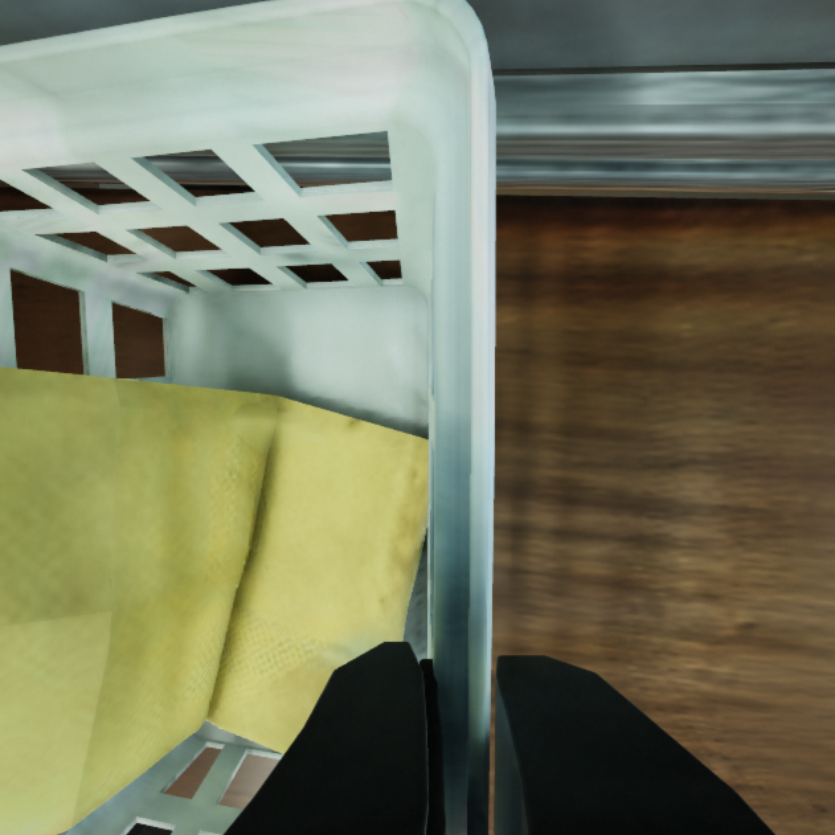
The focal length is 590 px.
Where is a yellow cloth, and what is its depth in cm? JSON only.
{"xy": [80, 514], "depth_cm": 8.8}
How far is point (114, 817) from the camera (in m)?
0.123
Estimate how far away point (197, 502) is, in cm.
10.6
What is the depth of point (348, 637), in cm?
11.3
